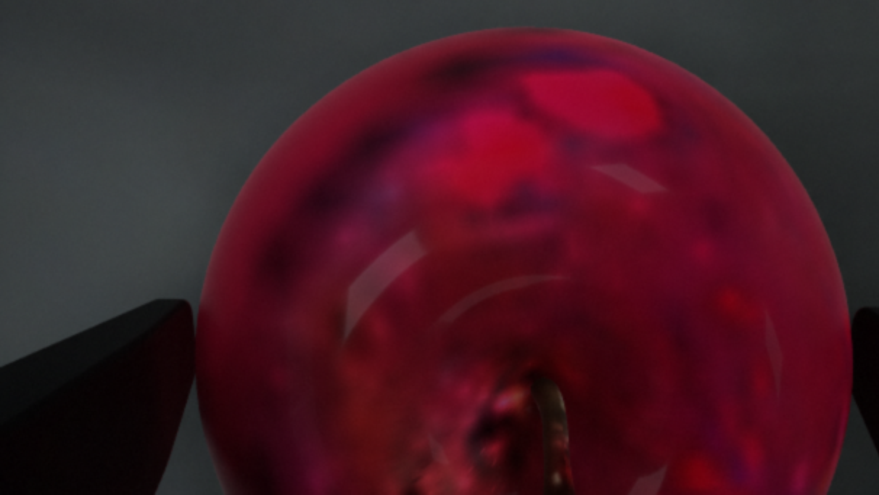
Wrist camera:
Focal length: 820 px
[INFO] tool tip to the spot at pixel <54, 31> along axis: 2.0 inches.
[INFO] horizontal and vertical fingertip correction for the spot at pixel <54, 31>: 3.1 inches left and 1.3 inches up.
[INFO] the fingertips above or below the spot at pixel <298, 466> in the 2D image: Above.
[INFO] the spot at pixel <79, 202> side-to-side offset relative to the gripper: 3.0 inches left.
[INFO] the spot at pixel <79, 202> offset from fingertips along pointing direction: 1.7 inches.
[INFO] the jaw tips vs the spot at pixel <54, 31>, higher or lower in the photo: Lower.
